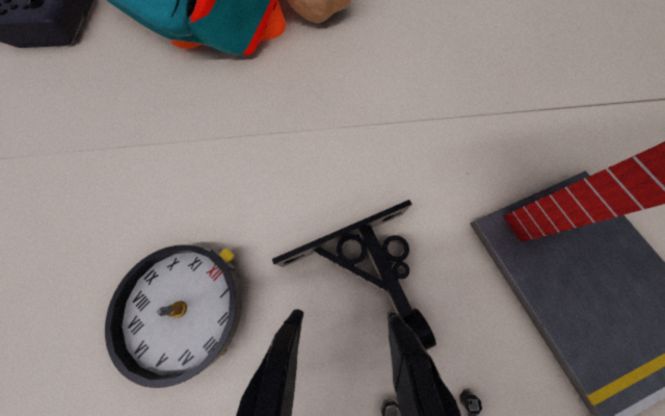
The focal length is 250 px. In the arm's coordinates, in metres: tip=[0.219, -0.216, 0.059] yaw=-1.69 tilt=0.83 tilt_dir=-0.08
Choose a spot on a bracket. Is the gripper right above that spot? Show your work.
Bracket: at (368, 233)
Where the gripper would land: (343, 305)
Gap right in the picture ≈ 0.021 m
Gap up in the picture ≈ 0.055 m
Picture right, in the arm's axes = (cos(yaw), sin(yaw)) = (cos(-1.69), sin(-1.69)) = (-0.119, -0.993)
Picture up, in the arm's axes = (-sin(yaw), cos(yaw)) = (0.993, -0.119)
Move = gap right × picture right + gap up × picture up = 0.021 × (-0.119, -0.993) + 0.055 × (0.993, -0.119) = (0.052, -0.027) m
New position = tip + move = (0.219, -0.216) + (0.052, -0.027) = (0.271, -0.243) m
Length of the move = √(0.052² + (-0.027)²) = 0.059 m
Lined up (within 0.02 m)? 0.059 ≥ 0.02, so no
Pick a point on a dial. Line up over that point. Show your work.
Dial: at (155, 317)
Where the gripper would land: (343, 305)
Gap right in the picture ≈ -0.143 m
Gap up in the picture ≈ -0.007 m
Picture right, in the arm's axes = (cos(yaw), sin(yaw)) = (cos(-1.69), sin(-1.69)) = (-0.119, -0.993)
Picture up, in the arm's axes = (-sin(yaw), cos(yaw)) = (0.993, -0.119)
Move = gap right × picture right + gap up × picture up = -0.143 × (-0.119, -0.993) + (-0.007) × (0.993, -0.119) = (0.010, 0.143) m
New position = tip + move = (0.219, -0.216) + (0.010, 0.143) = (0.229, -0.073) m
Length of the move = √(0.010² + 0.143²) = 0.143 m
Lined up already (within 0.02 m)? 0.143 ≥ 0.02, so no
